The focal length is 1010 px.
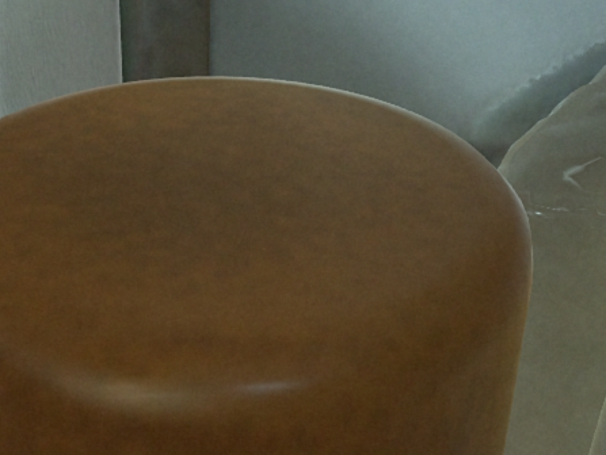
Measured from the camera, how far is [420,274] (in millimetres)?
44

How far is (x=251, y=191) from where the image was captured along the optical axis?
50 millimetres

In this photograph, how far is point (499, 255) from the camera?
4.6 cm

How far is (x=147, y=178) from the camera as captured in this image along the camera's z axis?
0.166 ft

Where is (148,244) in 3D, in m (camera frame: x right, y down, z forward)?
(-0.007, 0.001, 0.045)

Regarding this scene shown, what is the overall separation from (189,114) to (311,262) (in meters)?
0.017

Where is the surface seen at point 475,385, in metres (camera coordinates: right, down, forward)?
(0.007, 0.007, 0.044)

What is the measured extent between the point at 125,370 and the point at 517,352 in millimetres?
20

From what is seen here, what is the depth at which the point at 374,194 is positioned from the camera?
0.165 feet

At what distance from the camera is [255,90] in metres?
0.062

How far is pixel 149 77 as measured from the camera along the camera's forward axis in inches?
9.43

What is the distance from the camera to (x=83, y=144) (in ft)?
0.177

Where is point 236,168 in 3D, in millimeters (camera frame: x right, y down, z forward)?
(-3, -3, 52)

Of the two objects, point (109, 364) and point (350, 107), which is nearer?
point (109, 364)

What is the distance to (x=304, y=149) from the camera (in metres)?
0.054

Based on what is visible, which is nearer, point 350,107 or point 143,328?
point 143,328
